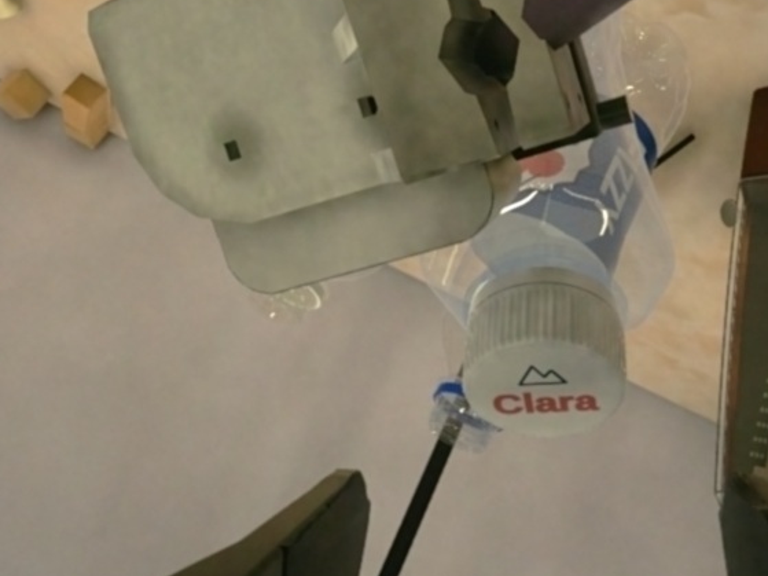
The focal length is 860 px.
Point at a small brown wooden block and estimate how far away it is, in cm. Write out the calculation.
Pixel: (24, 92)
Opposite edges: (4, 77), (38, 111)
Span in the image = √((38 - 4)² + (111 - 77)²) = 48 px
Real span ≈ 4.2 cm
Distance from the camera = focal length · real span / span in the image = 860 · 4.2 / 48 = 75.2 cm
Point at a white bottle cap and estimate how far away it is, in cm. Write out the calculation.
Pixel: (529, 362)
Opposite edges: (464, 360), (626, 360)
Span in the image = 626 - 464 = 162 px
Real span ≈ 2.9 cm
Distance from the camera = focal length · real span / span in the image = 860 · 2.9 / 162 = 15.4 cm
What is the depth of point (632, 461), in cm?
71.7
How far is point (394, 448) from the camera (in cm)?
68.7
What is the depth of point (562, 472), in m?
0.702
